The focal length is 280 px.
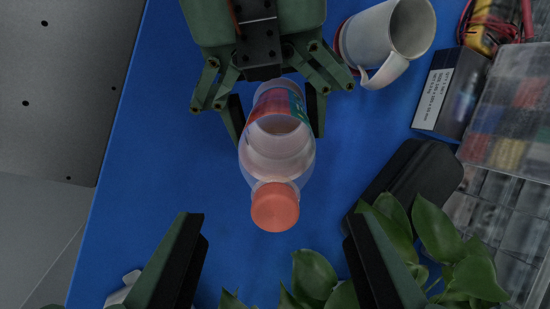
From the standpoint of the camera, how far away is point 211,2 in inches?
6.66

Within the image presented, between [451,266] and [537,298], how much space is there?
0.15 metres

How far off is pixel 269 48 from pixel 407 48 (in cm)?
29.5

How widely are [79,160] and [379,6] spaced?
0.74 m

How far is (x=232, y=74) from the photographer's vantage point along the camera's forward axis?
0.684ft

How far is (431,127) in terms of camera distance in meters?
0.45

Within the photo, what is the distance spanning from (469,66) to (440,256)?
11.83 inches

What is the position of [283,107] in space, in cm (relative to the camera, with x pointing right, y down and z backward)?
(0.7, -4.0, -23.2)

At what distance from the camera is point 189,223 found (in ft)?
0.41

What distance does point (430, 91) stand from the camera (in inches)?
18.31

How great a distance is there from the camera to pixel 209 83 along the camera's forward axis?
0.697ft

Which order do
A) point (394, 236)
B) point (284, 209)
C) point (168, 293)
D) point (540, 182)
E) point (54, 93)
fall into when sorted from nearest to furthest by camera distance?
point (168, 293) → point (284, 209) → point (394, 236) → point (540, 182) → point (54, 93)

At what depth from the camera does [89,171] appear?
27.85 inches

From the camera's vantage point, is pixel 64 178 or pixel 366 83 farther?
pixel 64 178

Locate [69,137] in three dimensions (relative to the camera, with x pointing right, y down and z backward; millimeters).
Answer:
(-506, -42, -679)

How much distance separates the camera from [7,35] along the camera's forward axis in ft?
1.99

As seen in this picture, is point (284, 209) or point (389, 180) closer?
point (284, 209)
